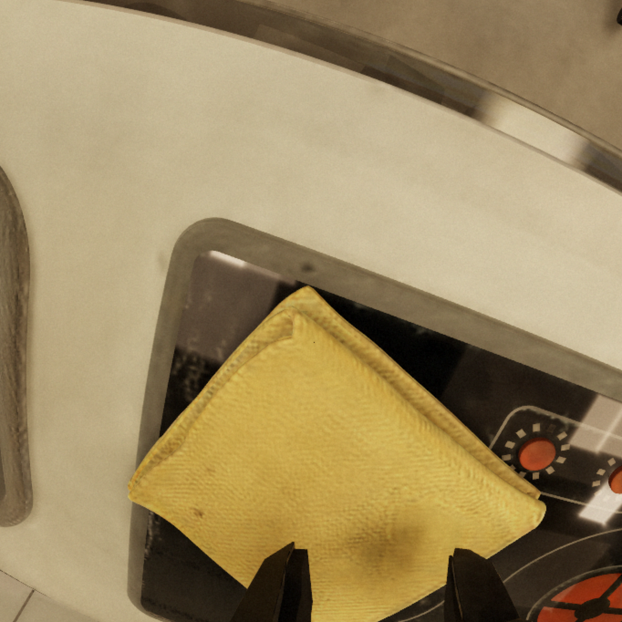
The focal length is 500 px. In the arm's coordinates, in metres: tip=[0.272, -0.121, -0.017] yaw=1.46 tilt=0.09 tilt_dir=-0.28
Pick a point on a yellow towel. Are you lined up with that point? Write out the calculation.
Yellow towel: pixel (410, 495)
Going straight down, the gripper lands at: (375, 530)
Error right in the image ≈ 0.011 m
Error up in the image ≈ 0.014 m
Image right, in the arm's axes = (cos(yaw), sin(yaw)) = (cos(1.46), sin(1.46)) = (0.111, 0.994)
Image up, in the arm's axes = (-sin(yaw), cos(yaw)) = (-0.994, 0.111)
Move = error right × image right + error up × image up = 0.011 × (0.111, 0.994) + 0.014 × (-0.994, 0.111) = (-0.013, 0.012) m
Target = tip + move = (0.272, -0.121) + (-0.013, 0.012) = (0.259, -0.109) m
Length of the move = √((-0.013)² + 0.012²) = 0.018 m
Lined up (within 0.02 m)? 0.018 < 0.02, so yes
